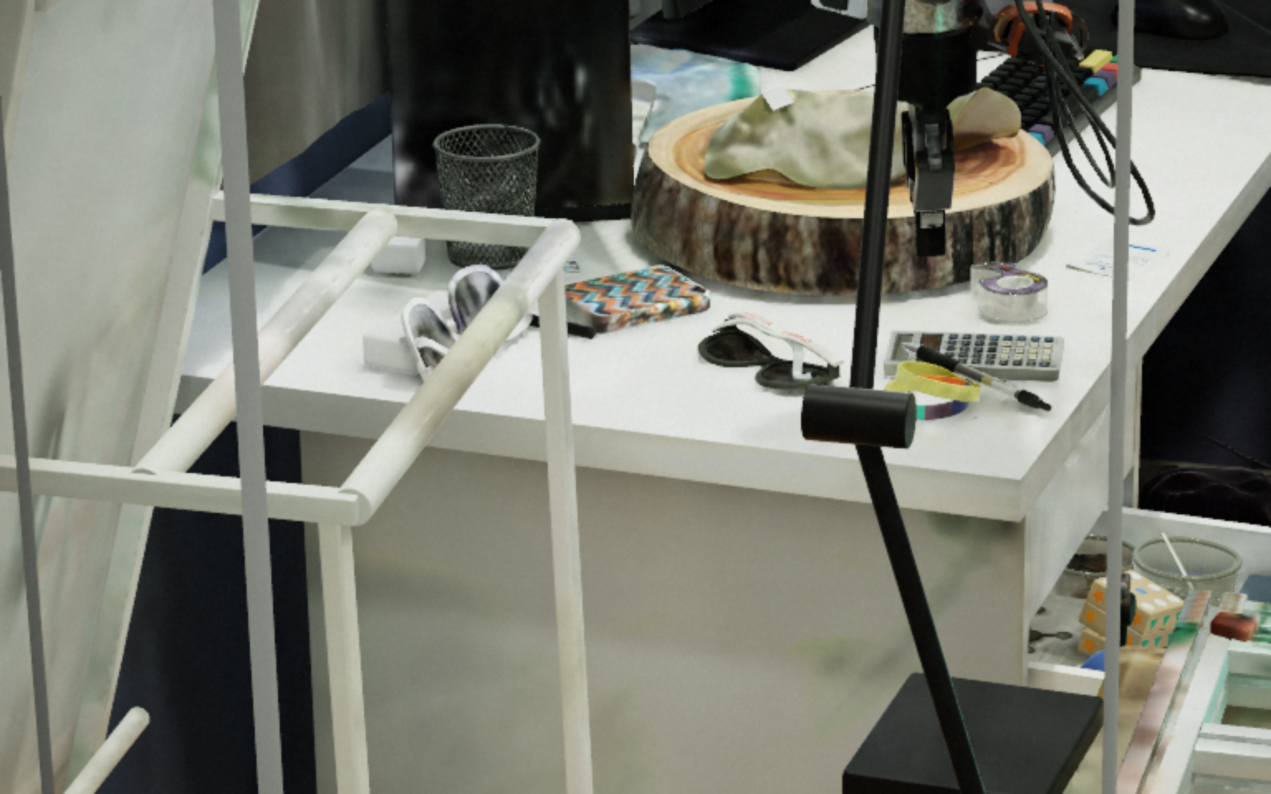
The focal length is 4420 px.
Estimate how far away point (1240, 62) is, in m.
4.057
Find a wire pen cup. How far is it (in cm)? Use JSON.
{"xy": [446, 205], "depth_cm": 359.1}
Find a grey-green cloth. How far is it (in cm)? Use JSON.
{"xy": [806, 129], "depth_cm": 357.8}
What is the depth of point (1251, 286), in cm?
477.2
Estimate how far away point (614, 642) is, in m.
3.411
